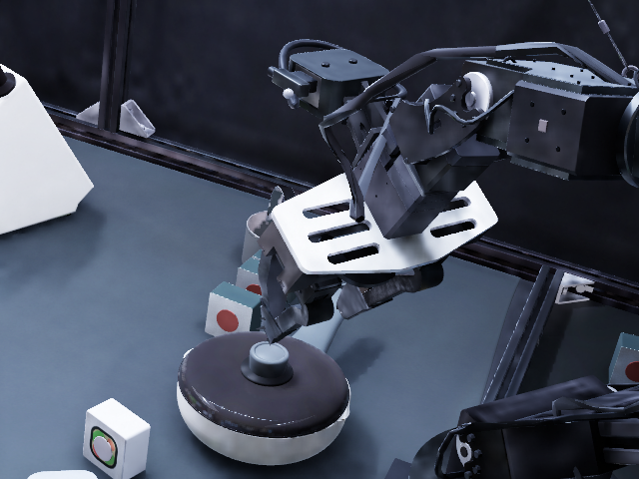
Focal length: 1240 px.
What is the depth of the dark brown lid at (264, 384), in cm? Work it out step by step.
Physical size ≈ 11.3 cm
Opposite edges: (178, 369), (349, 400)
Size in pixels = √((349 − 178)² + (400 − 369)²) = 174 px
Depth = focal length × physical size ÷ size in pixels = 1240 × 11.3 ÷ 174 = 80.5 cm
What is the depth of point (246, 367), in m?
0.81
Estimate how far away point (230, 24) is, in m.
1.09
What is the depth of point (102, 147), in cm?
116.6
